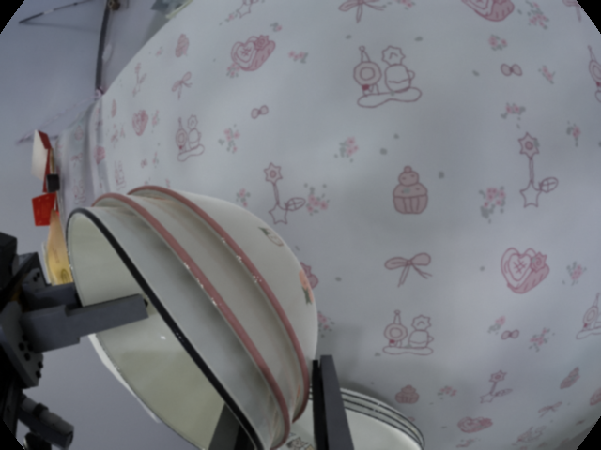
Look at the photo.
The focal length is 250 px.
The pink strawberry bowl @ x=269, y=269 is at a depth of 68 mm.
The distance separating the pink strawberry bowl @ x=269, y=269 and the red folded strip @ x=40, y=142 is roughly 762 mm.
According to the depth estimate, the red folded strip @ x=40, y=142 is 354 mm from the camera.
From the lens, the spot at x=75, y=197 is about 331 mm away.
